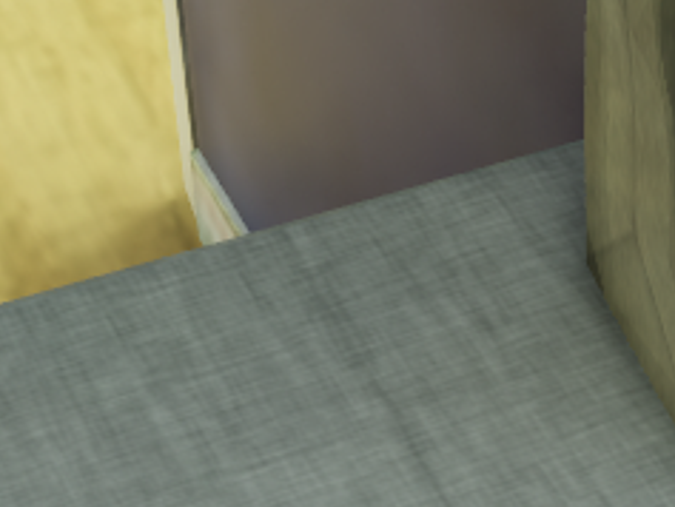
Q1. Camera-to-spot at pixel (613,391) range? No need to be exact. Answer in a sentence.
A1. The z-distance from the camera to the spot at pixel (613,391) is 1.2m.

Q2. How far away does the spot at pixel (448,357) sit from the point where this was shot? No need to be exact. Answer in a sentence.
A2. From the lens, the spot at pixel (448,357) is about 1.2m away.

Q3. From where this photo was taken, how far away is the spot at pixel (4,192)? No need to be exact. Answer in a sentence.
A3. The camera's distance to the spot at pixel (4,192) comes out to 2.6m.

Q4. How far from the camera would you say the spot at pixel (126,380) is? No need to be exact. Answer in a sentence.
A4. The depth of the spot at pixel (126,380) is 1.2m.

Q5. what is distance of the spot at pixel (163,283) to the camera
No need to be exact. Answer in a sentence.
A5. The z-distance from the camera to the spot at pixel (163,283) is 1.2m.

